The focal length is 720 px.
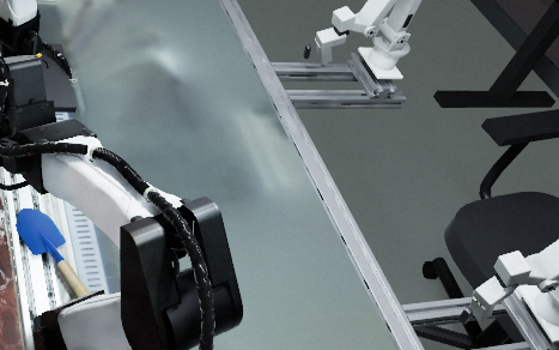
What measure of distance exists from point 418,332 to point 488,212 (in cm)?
40.3

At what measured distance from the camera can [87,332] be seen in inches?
29.91

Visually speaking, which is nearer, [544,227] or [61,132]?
[61,132]

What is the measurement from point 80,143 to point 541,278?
2.326 ft

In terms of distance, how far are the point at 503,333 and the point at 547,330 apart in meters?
0.836

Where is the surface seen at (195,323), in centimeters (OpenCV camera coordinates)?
(-7.2, 12.5, 61.6)

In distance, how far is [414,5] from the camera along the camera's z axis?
4.879 ft

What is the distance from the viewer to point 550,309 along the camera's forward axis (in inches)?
48.86

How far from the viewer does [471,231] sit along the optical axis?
187.5 centimetres

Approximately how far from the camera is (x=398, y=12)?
1515mm

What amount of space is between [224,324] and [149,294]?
8.6 cm

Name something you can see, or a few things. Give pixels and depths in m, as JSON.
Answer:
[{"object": "blue trowel", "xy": [41, 240], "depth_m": 1.053}]

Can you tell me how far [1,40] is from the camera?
3.775ft

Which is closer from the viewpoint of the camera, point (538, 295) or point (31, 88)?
point (31, 88)

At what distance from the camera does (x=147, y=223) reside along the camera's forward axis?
1.964 feet

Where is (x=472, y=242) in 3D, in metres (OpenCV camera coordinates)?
(0.452, 0.159, 1.849)

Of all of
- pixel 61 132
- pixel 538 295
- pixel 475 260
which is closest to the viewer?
pixel 61 132

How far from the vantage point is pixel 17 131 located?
76.4cm
